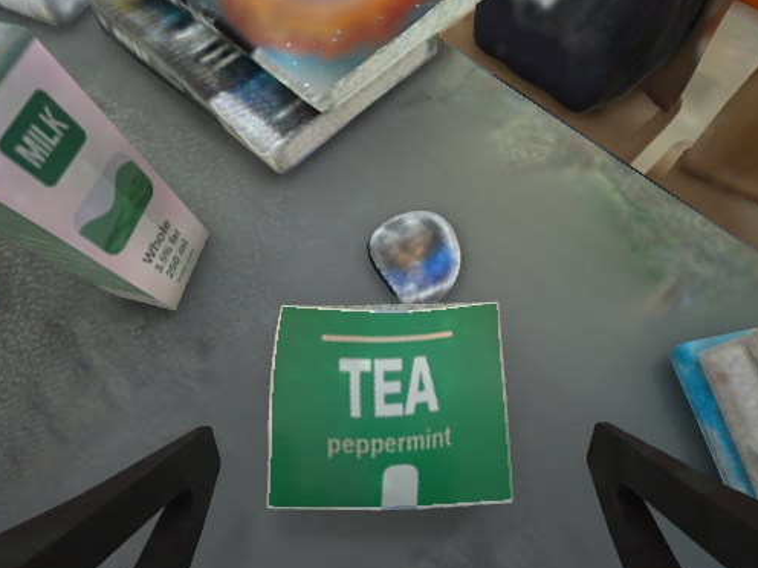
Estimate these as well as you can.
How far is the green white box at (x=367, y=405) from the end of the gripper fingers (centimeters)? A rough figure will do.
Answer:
3 centimeters
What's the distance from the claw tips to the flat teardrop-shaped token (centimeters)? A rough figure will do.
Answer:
16 centimeters
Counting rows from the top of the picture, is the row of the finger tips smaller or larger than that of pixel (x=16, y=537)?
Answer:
Smaller
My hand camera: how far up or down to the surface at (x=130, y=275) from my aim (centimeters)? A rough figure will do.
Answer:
Up 1 centimeter
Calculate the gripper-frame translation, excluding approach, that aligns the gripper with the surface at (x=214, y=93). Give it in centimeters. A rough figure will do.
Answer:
Left 12 centimeters and up 9 centimeters
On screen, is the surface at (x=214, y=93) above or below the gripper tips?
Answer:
Above
